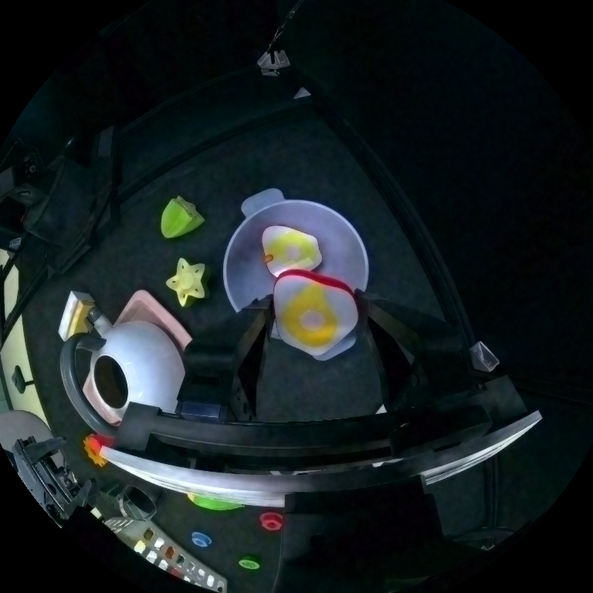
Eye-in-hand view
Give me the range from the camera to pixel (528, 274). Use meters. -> Maybe 0.113 meters.
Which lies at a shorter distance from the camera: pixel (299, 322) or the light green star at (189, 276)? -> Pixel (299, 322), by the look of it.
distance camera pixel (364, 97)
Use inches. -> Looks like 7.3 inches.
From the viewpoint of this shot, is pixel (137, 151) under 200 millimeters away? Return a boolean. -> False
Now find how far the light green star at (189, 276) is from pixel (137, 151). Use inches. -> About 11.4 inches apart.
